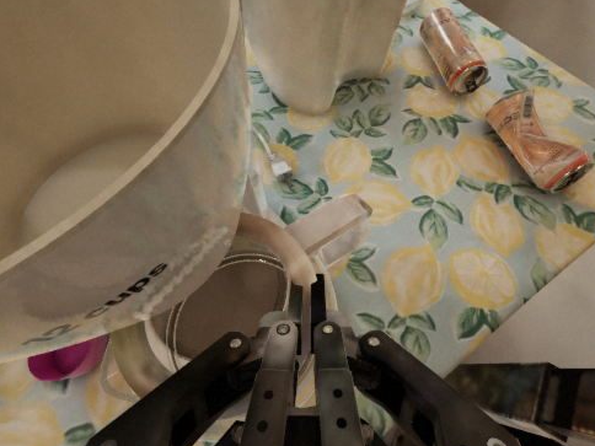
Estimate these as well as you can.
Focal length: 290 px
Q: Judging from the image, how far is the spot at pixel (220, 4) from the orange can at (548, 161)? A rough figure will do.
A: I get 17 inches.
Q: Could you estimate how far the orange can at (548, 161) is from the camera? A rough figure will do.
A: It's roughly 14 inches from the lens.
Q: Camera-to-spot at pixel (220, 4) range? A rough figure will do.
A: It's roughly 4 inches from the lens.
